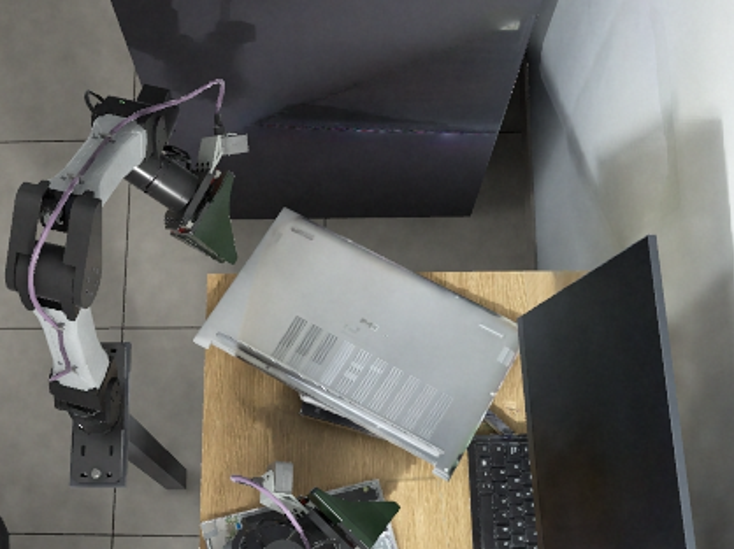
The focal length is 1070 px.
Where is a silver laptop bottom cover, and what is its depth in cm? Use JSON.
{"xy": [452, 370], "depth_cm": 146.3}
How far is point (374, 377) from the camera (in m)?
1.462
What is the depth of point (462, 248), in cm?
232.5
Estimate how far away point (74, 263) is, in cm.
115.8
